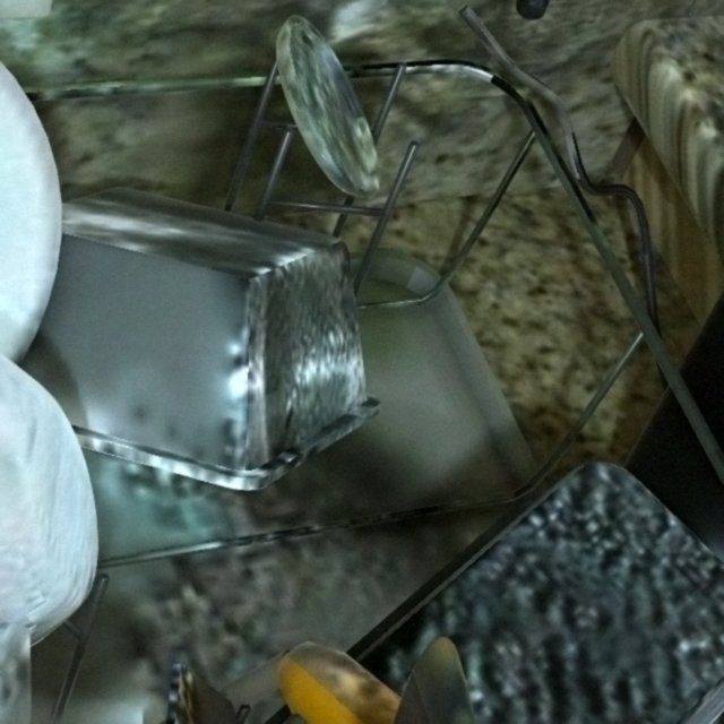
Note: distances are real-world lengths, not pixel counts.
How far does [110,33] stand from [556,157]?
195mm

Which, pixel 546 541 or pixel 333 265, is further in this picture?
pixel 333 265

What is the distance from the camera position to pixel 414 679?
0.555 meters

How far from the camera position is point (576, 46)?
1026 mm

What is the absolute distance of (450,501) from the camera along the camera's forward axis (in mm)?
961

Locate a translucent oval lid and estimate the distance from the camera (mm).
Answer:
(335, 129), 858 mm

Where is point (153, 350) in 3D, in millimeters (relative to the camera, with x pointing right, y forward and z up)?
(-74, 783, 4)

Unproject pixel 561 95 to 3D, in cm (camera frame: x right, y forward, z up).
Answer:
(9.6, 105.2, 12.8)

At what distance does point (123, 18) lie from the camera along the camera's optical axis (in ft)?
2.962

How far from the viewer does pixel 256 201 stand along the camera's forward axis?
1033 mm

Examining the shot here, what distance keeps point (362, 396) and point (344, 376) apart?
2.1cm

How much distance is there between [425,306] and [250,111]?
0.420 feet

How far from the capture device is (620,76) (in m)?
1.037

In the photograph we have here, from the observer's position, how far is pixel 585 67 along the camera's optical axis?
1041mm

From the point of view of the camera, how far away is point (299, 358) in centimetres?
81.2

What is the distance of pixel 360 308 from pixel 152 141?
124 mm

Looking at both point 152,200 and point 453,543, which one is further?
point 453,543

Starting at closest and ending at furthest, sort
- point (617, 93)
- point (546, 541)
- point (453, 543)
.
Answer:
point (546, 541) → point (453, 543) → point (617, 93)
